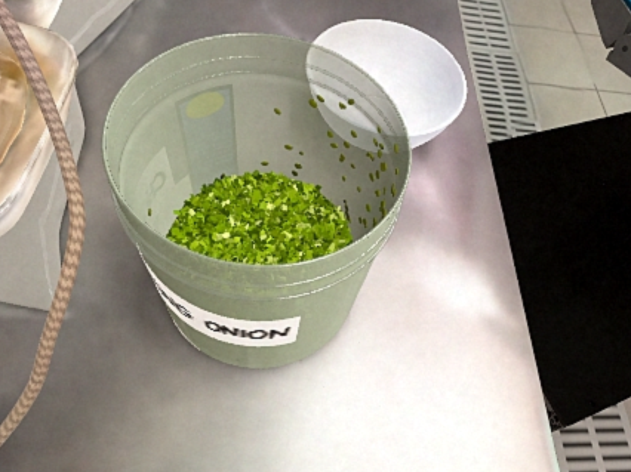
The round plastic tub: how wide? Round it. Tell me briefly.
The real width of the round plastic tub is roughly 5 inches.

